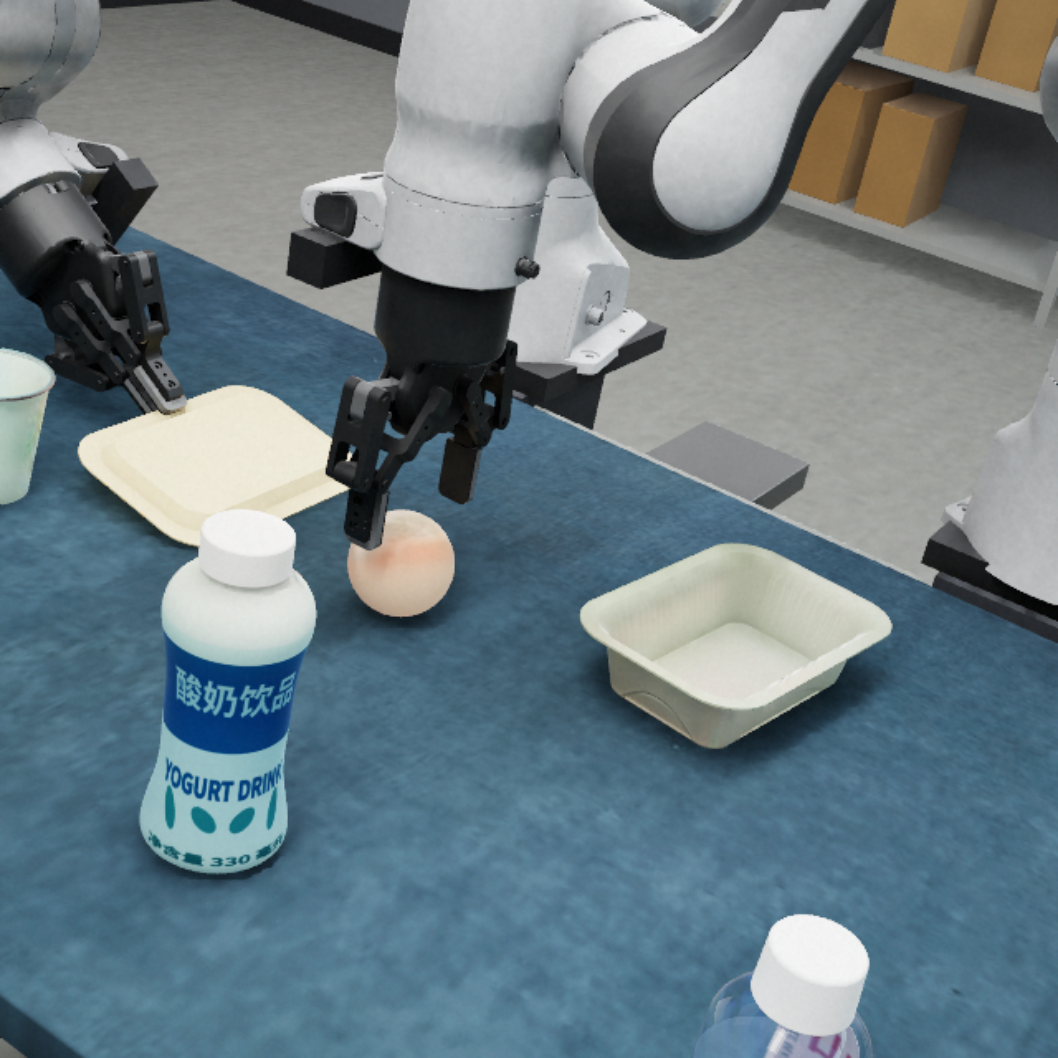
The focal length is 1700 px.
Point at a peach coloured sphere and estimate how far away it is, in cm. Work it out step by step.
Location: (410, 539)
Edges: (363, 599), (443, 530)
Size in the image = √((443 - 363)² + (599 - 530)²) = 106 px
True size ≈ 6.2 cm
Depth = focal length × true size / size in the image = 1700 × 6.2 / 106 = 99.4 cm
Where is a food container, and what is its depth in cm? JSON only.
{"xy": [688, 619], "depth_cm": 105.3}
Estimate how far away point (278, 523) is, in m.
0.754
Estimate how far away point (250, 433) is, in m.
1.155
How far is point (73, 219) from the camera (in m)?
1.145
